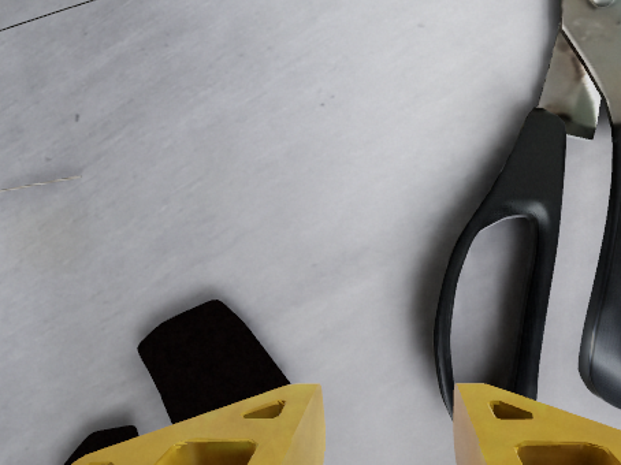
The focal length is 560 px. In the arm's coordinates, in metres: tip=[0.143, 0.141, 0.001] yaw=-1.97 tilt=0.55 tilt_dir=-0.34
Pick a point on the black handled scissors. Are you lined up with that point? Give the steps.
Black handled scissors: pixel (605, 368)
Spot straight below the gripper: (397, 349)
Error right in the picture: about 0.051 m
Error up in the picture: about -0.003 m
Picture right, in the arm's axes = (cos(yaw), sin(yaw)) = (cos(-1.97), sin(-1.97)) = (-0.389, -0.921)
Picture up, in the arm's axes = (-sin(yaw), cos(yaw)) = (0.921, -0.389)
Move = error right * picture right + error up * picture up = 0.051 * (-0.389, -0.921) + (-0.003) * (0.921, -0.389) = (-0.023, -0.046) m
Goal = tip + move = (0.143, 0.141) + (-0.023, -0.046) = (0.120, 0.095) m
Length of the move = sqrt((-0.023)^2 + (-0.046)^2) = 0.051 m
Lined up (within 0.02 m)? 0.051 >= 0.02, so no
